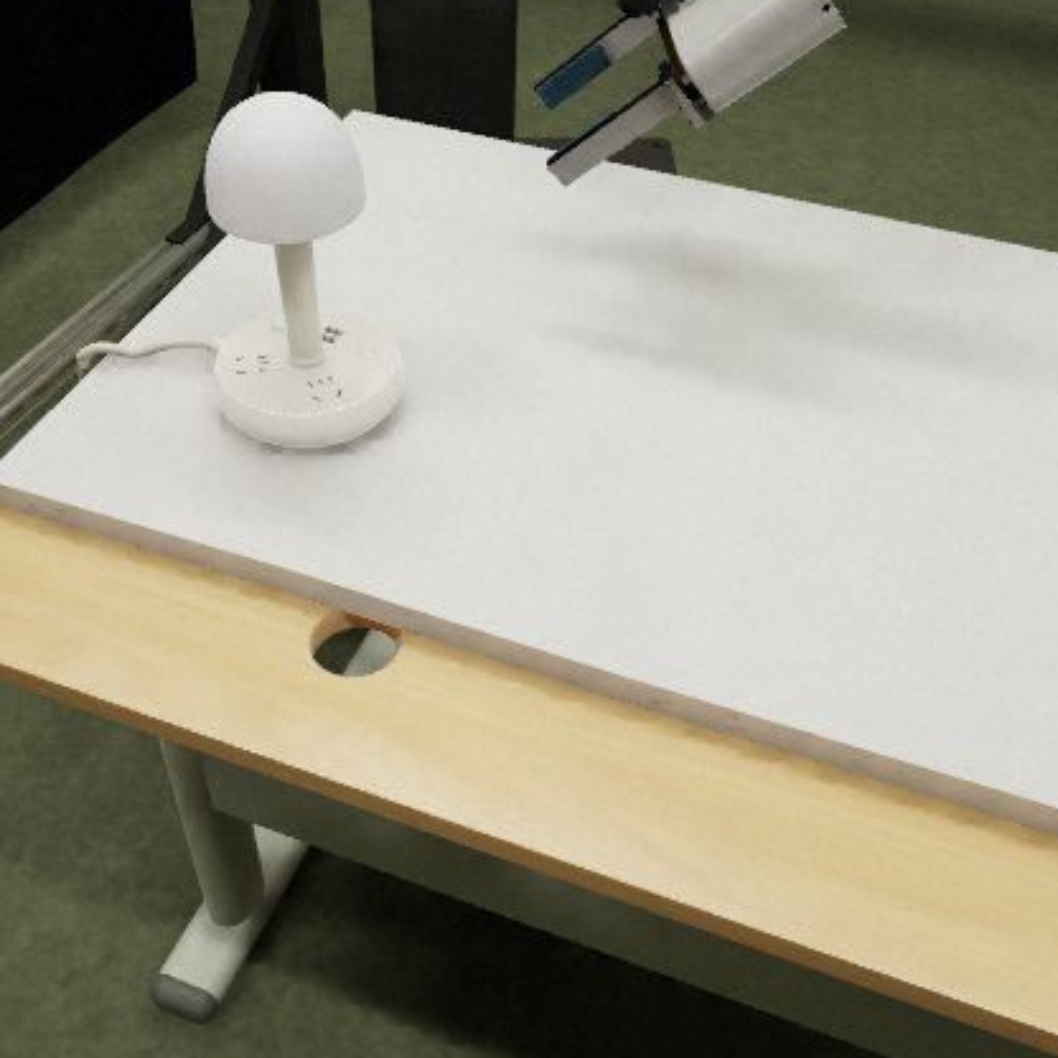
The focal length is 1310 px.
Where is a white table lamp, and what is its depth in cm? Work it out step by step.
Location: (314, 181)
Opposite edges: (291, 92), (313, 447)
Size in the image = √((313 - 291)² + (447 - 92)²) = 356 px
Physical size ≈ 20.2 cm
Depth = focal length · physical size / size in the image = 1310 · 20.2 / 356 = 74.3 cm
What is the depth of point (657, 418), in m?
0.82
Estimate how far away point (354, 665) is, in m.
1.40
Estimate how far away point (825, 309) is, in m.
0.91
